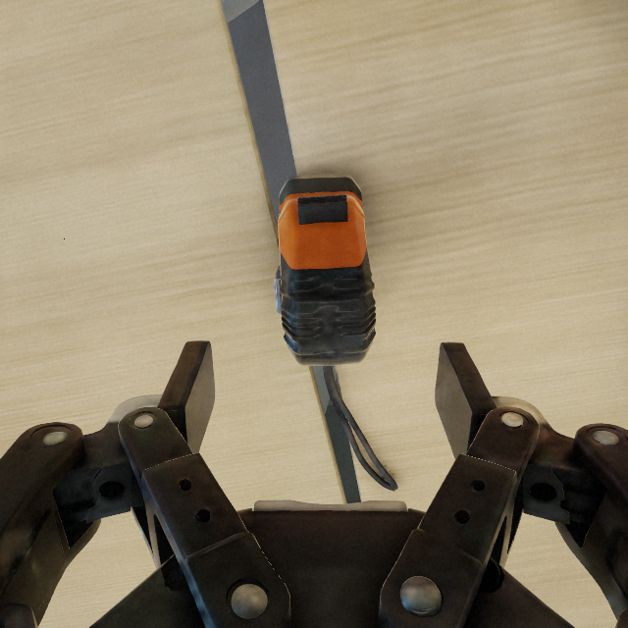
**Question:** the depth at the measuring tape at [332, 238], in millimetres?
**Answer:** 204 millimetres.

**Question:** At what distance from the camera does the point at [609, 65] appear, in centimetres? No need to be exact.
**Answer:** 23 centimetres.

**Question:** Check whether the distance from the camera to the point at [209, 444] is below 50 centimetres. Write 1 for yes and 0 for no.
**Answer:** 1

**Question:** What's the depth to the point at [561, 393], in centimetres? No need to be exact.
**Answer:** 30 centimetres.

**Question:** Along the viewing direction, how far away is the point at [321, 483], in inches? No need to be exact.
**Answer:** 13 inches.

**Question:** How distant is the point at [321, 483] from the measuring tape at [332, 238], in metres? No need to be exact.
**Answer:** 0.18 metres.

